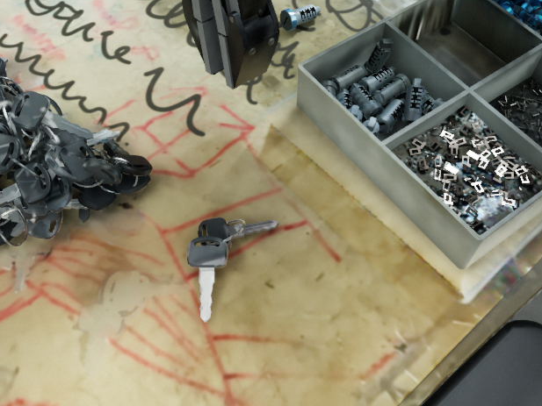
the spot at x=147, y=21 camera depth: 508 mm
depth reading for the spot at x=428, y=5: 475 mm
viewer distance to the grey lock cylinder at x=411, y=101: 441 mm
nearest to cam (the spot at x=473, y=74|the spot at x=258, y=31): The spot at x=258, y=31
spatial distance the grey lock cylinder at x=411, y=101 to the spot at x=428, y=5: 90 mm
the spot at x=368, y=59 vs the spot at x=464, y=192 farther: The spot at x=368, y=59
